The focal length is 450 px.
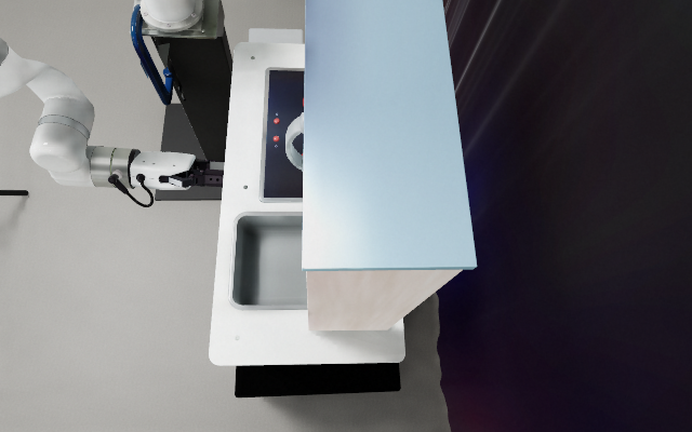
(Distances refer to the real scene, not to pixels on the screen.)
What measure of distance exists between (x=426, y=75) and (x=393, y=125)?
0.060 m

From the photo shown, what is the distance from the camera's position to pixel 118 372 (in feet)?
4.525

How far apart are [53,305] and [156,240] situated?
0.362 m

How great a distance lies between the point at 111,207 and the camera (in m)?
1.565

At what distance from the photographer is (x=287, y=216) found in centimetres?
74.9

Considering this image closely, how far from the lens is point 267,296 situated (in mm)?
753

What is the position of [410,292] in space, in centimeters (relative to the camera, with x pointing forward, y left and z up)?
(42.6, -6.1, -7.2)

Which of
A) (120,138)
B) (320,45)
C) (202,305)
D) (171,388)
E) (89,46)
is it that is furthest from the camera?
(89,46)

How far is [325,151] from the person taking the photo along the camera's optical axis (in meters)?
0.353

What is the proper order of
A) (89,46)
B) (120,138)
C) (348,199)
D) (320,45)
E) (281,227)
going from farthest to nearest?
(89,46), (120,138), (281,227), (320,45), (348,199)

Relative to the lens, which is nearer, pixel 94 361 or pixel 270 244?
pixel 270 244

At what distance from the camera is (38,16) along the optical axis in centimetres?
183.2

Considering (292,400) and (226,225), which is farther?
(292,400)

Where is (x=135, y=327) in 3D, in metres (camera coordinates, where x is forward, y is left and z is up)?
(1.429, 0.664, -0.353)

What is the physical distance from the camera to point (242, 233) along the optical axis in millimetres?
766

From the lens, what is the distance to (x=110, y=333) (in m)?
1.418

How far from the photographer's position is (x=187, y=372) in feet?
4.571

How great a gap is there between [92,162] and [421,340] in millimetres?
1093

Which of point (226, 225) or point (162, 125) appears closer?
point (226, 225)

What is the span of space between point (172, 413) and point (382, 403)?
2.072 ft

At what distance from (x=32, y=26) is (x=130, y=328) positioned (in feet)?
4.310

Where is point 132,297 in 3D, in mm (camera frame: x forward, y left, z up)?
(1462, 689, -264)

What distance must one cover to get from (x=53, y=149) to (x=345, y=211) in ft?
1.979
